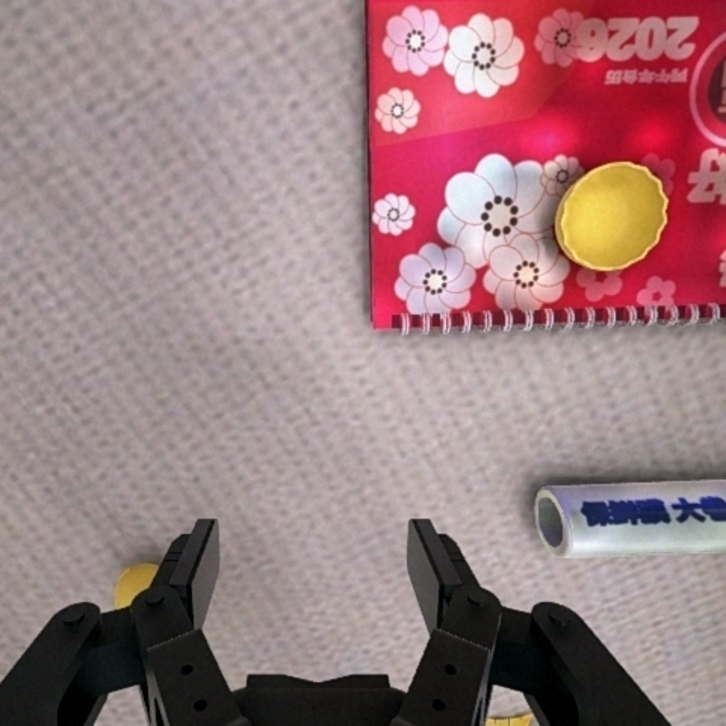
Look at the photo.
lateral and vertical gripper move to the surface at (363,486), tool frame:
Right 3 cm; down 3 cm.
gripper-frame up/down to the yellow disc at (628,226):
Up 12 cm.
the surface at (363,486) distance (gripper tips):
11 cm.
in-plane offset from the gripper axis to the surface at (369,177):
Right 3 cm; up 14 cm.
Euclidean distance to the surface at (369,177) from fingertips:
17 cm.
